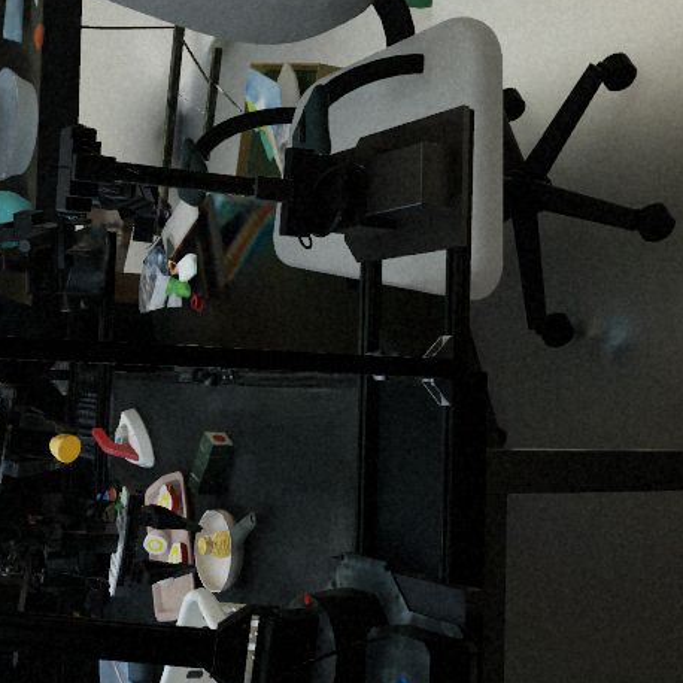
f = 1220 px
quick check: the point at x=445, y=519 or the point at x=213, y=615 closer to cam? point at x=445, y=519
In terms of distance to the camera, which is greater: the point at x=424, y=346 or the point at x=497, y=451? point at x=424, y=346
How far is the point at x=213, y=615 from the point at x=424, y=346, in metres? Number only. 0.97
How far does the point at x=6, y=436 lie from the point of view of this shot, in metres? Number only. 1.67
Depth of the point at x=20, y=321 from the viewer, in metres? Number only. 2.34
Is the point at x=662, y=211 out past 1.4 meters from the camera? Yes
